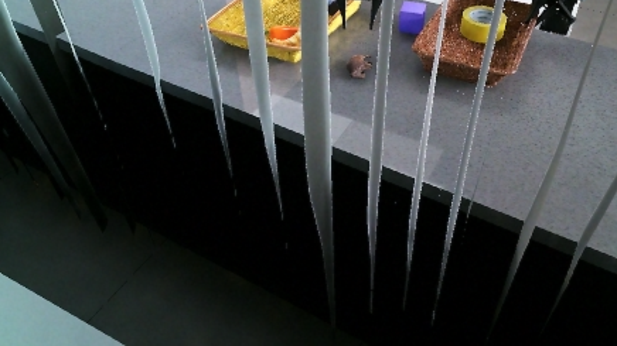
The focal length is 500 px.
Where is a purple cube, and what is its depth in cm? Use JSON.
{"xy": [406, 24], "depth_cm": 130.7}
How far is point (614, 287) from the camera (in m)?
0.90
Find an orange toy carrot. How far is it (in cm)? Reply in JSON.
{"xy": [282, 31], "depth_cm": 123.5}
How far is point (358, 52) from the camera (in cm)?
124.4
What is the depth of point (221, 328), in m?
1.57
